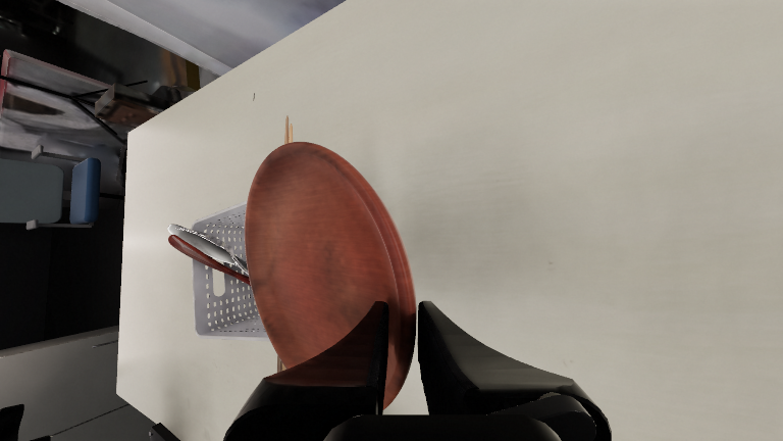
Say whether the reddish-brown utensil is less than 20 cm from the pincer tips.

No.

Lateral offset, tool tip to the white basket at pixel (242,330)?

Best guess: 18 cm to the left.

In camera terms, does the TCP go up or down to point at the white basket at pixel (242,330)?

Nudge it down.

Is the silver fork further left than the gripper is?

Yes.

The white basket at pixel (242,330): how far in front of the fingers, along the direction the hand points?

18 cm in the pointing direction.

